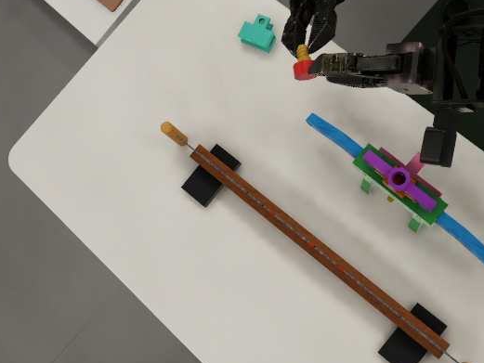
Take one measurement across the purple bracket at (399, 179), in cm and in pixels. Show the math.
Real size ≈ 13.4 cm
Edges: (368, 150), (431, 210)
Size in the image = √((431 - 368)² + (210 - 150)²) = 87 px
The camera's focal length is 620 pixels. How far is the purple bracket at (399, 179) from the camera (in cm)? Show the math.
Distance = focal length · real size / size in the image = 620 · 13.4 / 87 = 95.5 cm
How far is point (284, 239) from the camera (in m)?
1.103
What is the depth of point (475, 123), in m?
1.531
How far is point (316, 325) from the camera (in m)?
1.061
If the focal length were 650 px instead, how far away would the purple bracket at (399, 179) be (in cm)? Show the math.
Distance = focal length · real size / size in the image = 650 · 13.4 / 87 = 100.1 cm
